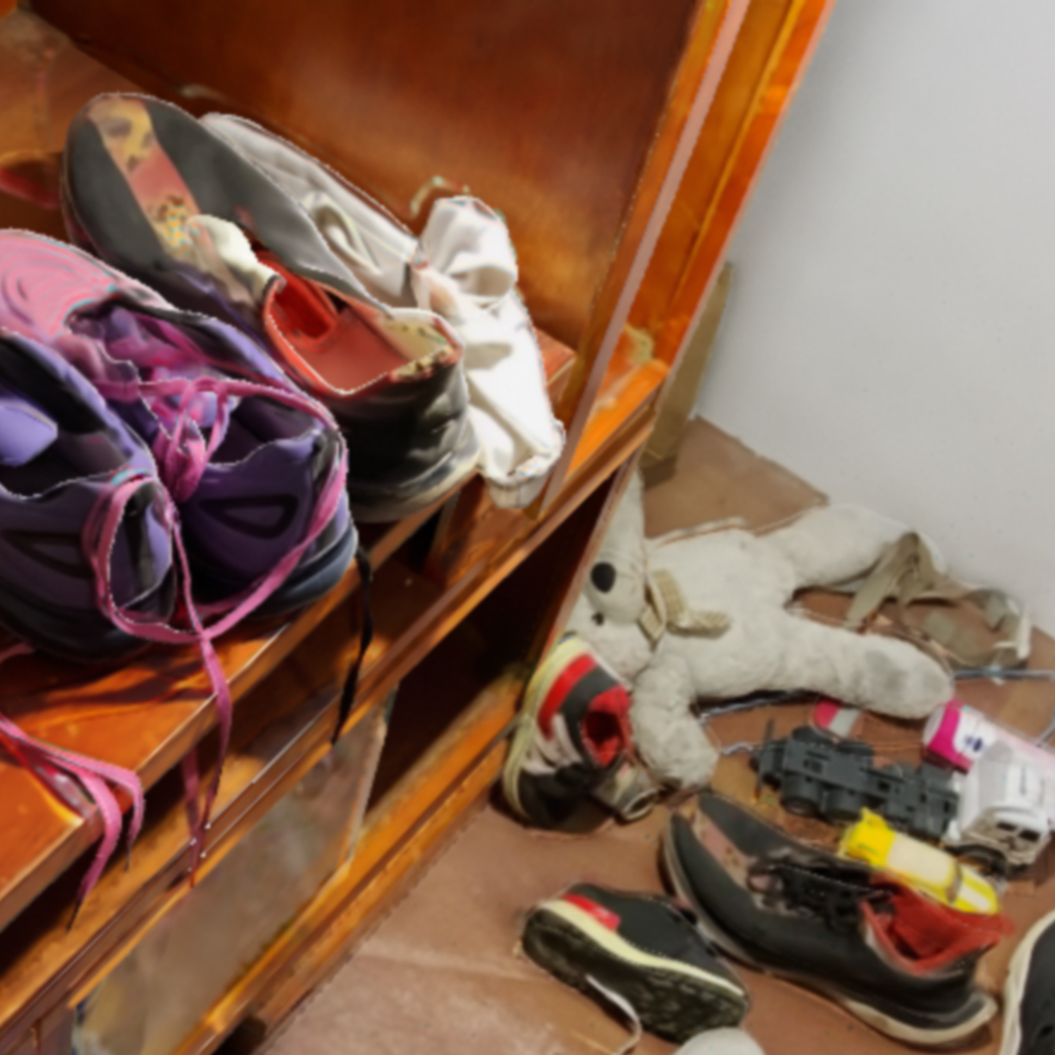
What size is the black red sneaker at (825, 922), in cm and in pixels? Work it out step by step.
Actual size ≈ 31.9 cm
Edges: (661, 835), (987, 1008)
Size in pixels = sqrt((987 - 661)^2 + (1008 - 835)^2) = 369 px
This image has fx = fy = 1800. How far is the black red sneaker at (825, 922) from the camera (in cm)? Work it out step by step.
Distance = focal length * actual size / size in pixels = 1800 * 31.9 / 369 = 155.6 cm
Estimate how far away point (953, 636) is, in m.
1.884
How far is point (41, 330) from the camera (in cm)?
93.3
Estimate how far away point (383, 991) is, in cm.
156.3
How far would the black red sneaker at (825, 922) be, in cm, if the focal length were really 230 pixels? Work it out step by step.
Distance = focal length * actual size / size in pixels = 230 * 31.9 / 369 = 19.9 cm
